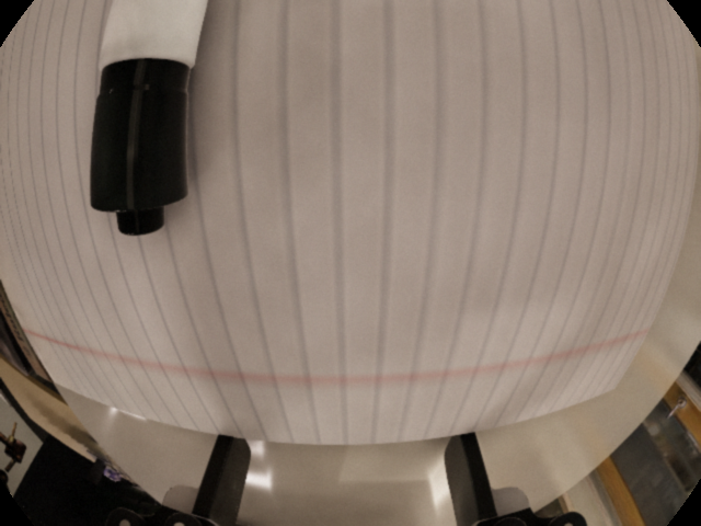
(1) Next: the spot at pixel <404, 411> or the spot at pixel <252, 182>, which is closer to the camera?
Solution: spot at pixel <252, 182>
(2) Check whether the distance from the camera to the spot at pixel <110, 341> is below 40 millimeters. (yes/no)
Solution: No.
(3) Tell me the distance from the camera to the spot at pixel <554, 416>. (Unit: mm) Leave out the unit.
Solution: 95
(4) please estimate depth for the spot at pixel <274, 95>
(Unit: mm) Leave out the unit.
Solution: 40
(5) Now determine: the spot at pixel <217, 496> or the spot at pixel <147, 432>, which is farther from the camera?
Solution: spot at pixel <147, 432>
